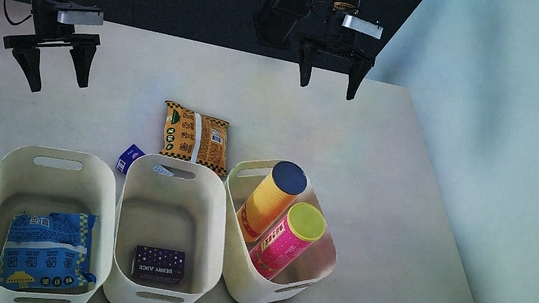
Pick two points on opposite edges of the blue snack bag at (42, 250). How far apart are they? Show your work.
True size ≈ 13.2 cm
Edge pixels: (2, 250), (89, 251)
Apparent size = √((89 - 2)² + (251 - 250)²) = 87 px
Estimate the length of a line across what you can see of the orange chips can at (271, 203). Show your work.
True size ≈ 6.4 cm
Edge pixels: (256, 189), (282, 213)
Apparent size = √((282 - 256)² + (213 - 189)²) = 35 px
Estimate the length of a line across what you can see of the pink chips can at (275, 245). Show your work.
True size ≈ 6.5 cm
Edge pixels: (266, 235), (291, 262)
Apparent size = √((291 - 266)² + (262 - 235)²) = 37 px
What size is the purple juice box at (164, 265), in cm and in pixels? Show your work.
True size ≈ 9.1 cm
Edge pixels: (132, 261), (184, 268)
Apparent size = √((184 - 132)² + (268 - 261)²) = 52 px
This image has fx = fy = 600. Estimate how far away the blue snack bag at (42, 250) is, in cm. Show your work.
Depth = focal length × true size / apparent size = 600 × 13.2 / 87 = 91.0 cm
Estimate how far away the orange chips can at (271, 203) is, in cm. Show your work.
Depth = focal length × true size / apparent size = 600 × 6.4 / 35 = 109.7 cm
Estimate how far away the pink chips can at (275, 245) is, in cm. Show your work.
Depth = focal length × true size / apparent size = 600 × 6.5 / 37 = 105.4 cm
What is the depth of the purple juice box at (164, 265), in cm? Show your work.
Depth = focal length × true size / apparent size = 600 × 9.1 / 52 = 105.0 cm
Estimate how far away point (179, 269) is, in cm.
105.5
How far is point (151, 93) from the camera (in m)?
1.286
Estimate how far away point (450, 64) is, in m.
1.535
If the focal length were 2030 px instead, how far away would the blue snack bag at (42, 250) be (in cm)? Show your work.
Depth = focal length × true size / apparent size = 2030 × 13.2 / 87 = 308.0 cm
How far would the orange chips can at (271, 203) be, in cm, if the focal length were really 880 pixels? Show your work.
Depth = focal length × true size / apparent size = 880 × 6.4 / 35 = 160.9 cm
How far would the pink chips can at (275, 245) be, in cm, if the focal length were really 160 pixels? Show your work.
Depth = focal length × true size / apparent size = 160 × 6.5 / 37 = 28.1 cm
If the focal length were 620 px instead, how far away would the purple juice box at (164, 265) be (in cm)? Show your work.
Depth = focal length × true size / apparent size = 620 × 9.1 / 52 = 108.5 cm
